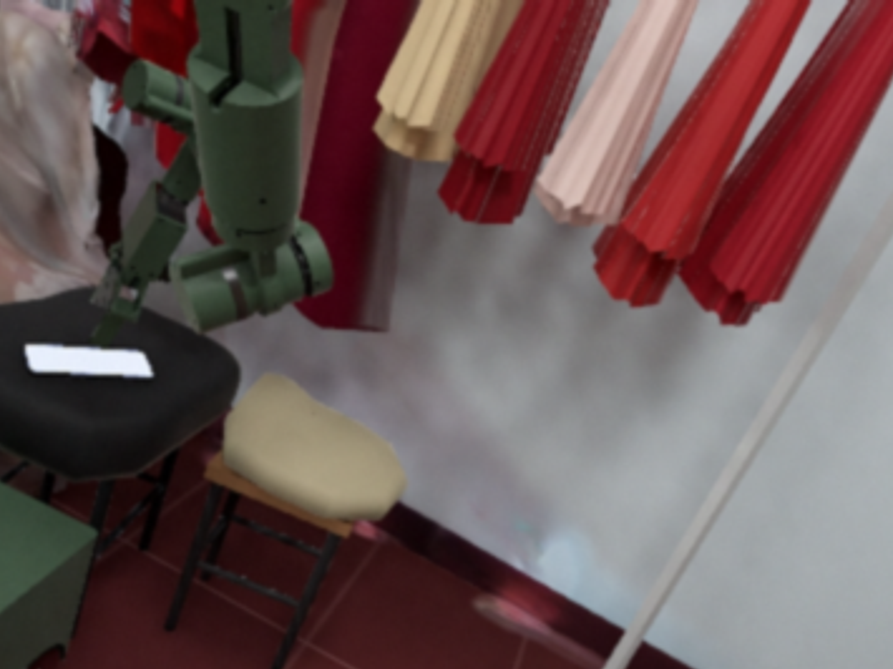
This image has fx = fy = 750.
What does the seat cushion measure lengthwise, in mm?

298

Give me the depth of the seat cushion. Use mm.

1141

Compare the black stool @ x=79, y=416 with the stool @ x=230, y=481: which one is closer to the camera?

black stool

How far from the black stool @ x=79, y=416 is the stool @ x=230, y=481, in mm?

239

